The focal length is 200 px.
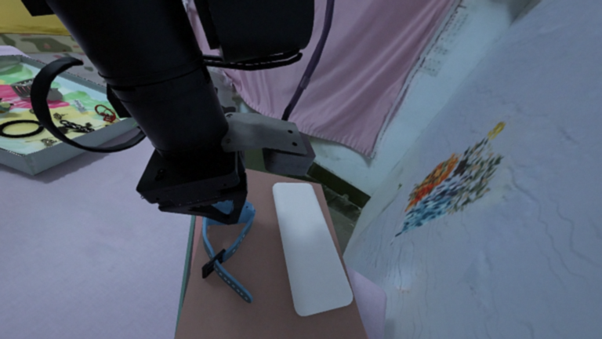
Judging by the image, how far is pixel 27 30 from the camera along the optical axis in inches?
27.70

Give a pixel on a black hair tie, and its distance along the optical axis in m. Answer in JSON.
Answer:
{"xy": [34, 133], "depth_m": 0.375}

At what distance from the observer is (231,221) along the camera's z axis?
0.705 ft

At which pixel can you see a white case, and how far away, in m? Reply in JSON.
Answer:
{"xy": [305, 231], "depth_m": 0.259}

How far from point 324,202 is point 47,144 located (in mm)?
527

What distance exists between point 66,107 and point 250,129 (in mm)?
594

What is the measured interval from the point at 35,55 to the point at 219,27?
123.7cm

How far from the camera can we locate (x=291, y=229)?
254 mm

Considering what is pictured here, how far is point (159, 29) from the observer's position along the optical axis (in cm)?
9.7

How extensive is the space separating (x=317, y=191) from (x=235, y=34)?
0.277m

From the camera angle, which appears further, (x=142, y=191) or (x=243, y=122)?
(x=243, y=122)

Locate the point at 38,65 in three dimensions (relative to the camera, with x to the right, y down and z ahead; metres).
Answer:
(-0.671, -0.266, 0.500)

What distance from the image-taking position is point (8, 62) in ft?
1.570

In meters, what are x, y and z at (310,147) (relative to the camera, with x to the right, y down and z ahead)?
(0.009, -0.021, 0.184)

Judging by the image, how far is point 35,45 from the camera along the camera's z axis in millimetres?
722

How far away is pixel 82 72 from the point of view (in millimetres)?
875

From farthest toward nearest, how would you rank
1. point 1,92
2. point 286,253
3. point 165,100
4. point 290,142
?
point 1,92 > point 286,253 > point 290,142 > point 165,100

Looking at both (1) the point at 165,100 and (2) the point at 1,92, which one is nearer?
(1) the point at 165,100

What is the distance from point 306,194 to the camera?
310 millimetres
